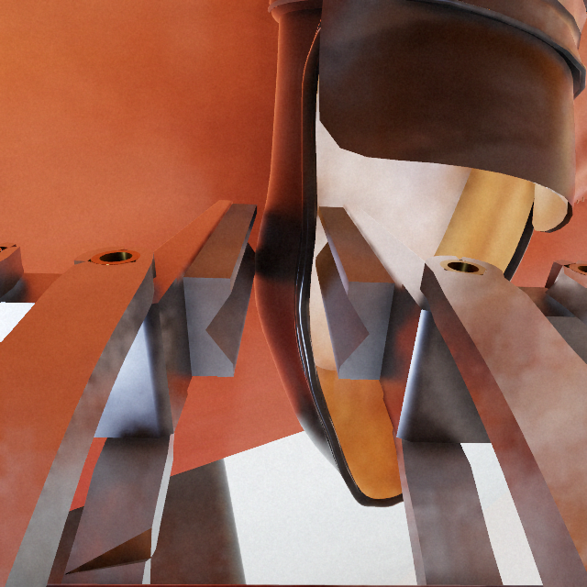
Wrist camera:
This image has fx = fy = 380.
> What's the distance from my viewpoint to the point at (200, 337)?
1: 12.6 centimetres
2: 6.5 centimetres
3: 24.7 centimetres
2
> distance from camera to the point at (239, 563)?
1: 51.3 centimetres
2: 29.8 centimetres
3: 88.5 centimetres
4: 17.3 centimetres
2
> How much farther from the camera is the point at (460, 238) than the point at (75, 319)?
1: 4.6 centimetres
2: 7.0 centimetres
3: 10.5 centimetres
3
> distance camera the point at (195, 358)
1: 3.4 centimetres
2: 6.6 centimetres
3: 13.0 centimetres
2
